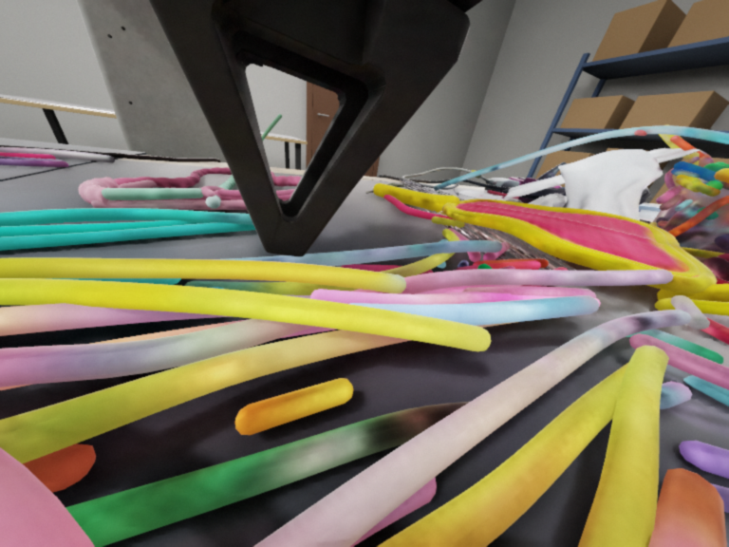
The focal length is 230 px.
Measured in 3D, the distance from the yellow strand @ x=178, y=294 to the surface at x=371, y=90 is 7.3 cm.
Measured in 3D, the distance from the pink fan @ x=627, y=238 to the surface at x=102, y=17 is 64.6 cm.
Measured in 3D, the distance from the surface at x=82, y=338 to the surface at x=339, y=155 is 8.9 cm.
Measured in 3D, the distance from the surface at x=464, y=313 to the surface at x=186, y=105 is 55.5 cm.
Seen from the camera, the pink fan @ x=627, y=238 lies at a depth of 15.2 cm.
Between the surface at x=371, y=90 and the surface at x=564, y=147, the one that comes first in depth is the surface at x=371, y=90.
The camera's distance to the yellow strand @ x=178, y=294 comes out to 5.2 cm.
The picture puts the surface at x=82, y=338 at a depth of 6.3 cm.
